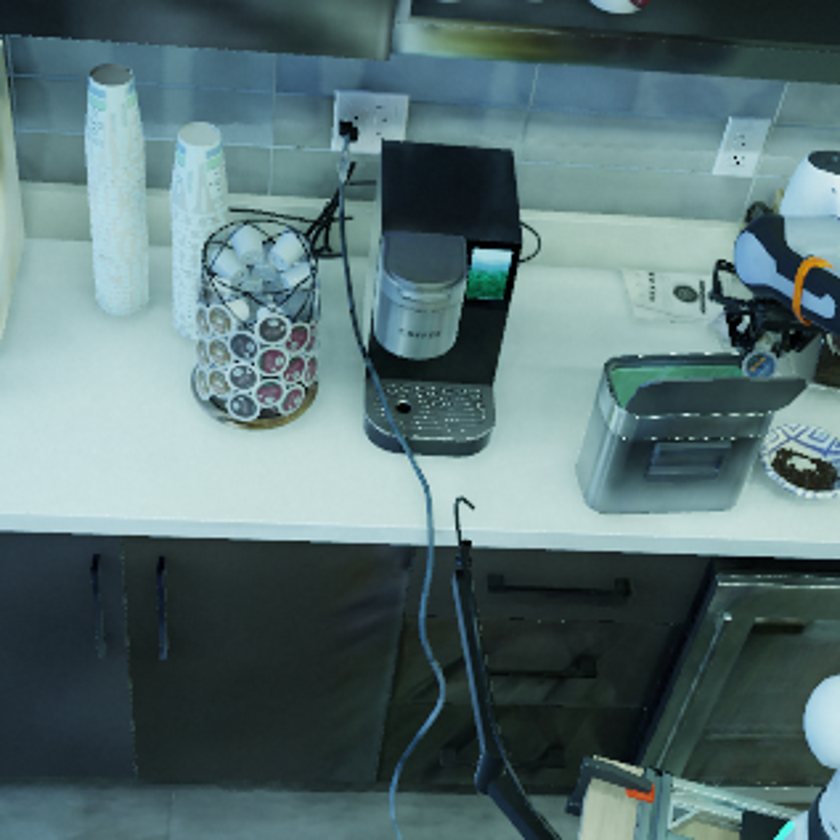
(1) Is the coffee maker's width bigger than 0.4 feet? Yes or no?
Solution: yes
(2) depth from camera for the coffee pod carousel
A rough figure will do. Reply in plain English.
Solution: I'd estimate 6 feet.
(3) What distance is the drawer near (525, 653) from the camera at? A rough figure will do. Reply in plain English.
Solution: I'd say 7 feet.
